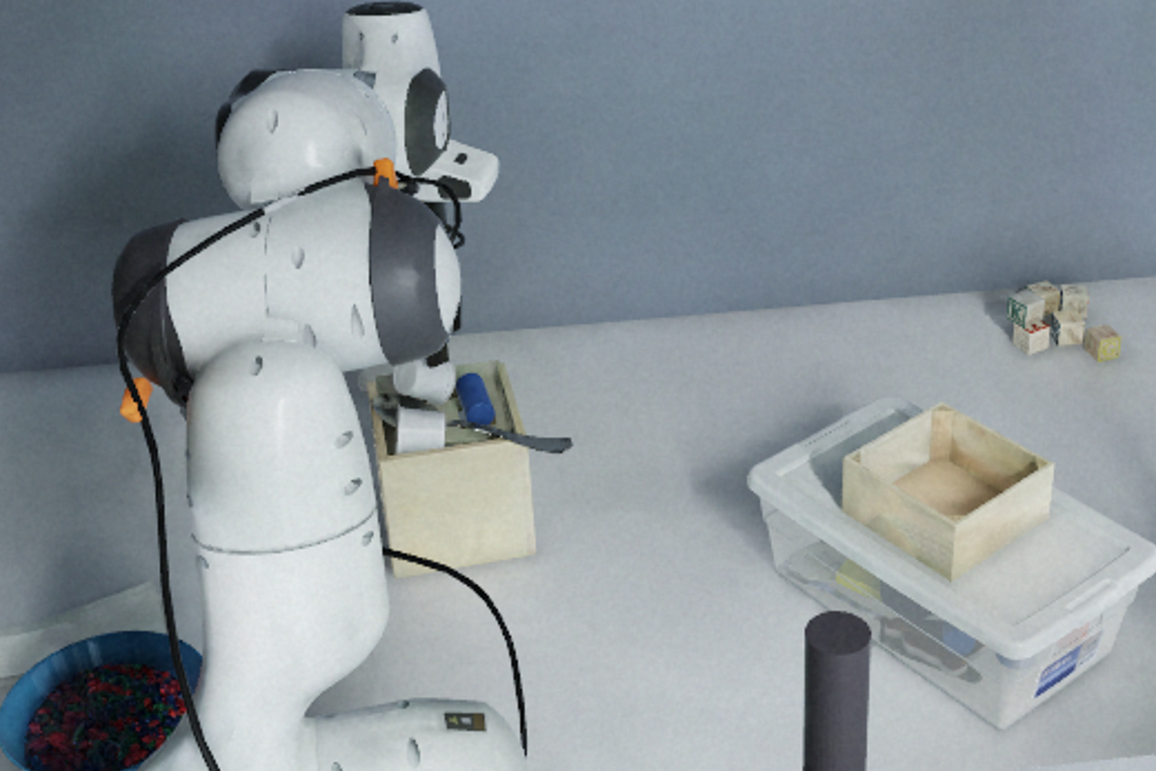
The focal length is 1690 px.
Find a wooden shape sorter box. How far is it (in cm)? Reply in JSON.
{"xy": [445, 489], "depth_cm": 161.0}
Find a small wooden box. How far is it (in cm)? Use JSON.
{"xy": [965, 485], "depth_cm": 155.4}
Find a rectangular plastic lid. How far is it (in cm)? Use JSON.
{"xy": [1008, 607], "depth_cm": 141.1}
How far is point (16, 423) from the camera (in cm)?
190.1
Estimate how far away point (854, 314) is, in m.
2.048
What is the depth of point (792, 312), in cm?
205.7
